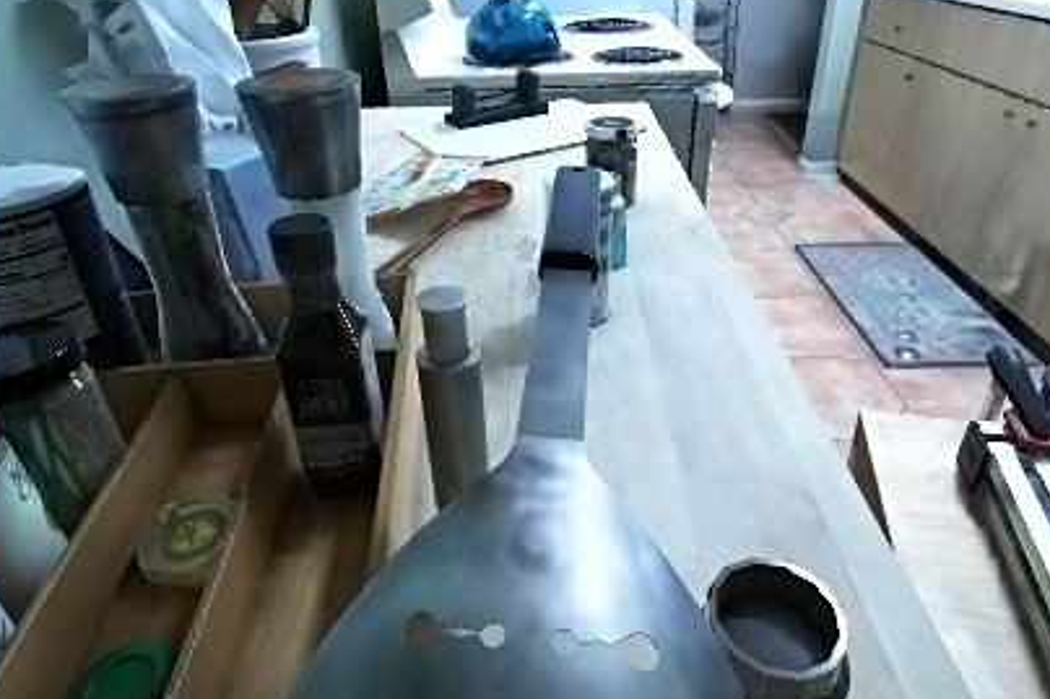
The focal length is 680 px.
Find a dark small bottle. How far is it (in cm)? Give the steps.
Pixel: (352, 443)
Edge pixels: (283, 391), (376, 374)
Span in the image = sqrt((376 - 283)**2 + (391 - 374)**2) = 95 px
True span ~ 4.3 cm
Depth = focal length * true span / span in the image = 680 * 4.3 / 95 = 30.8 cm
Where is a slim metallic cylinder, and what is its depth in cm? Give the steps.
Pixel: (448, 385)
Edge pixels: (421, 400), (483, 394)
Span in the image = sqrt((483 - 421)**2 + (400 - 394)**2) = 62 px
True span ~ 2.4 cm
Depth = focal length * true span / span in the image = 680 * 2.4 / 62 = 26.3 cm
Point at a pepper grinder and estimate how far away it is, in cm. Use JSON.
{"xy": [180, 287], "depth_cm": 39.6}
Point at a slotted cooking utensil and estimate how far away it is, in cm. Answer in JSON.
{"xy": [549, 554], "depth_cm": 8.4}
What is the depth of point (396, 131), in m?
0.98
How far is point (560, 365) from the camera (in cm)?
12.9
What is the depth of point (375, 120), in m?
1.03
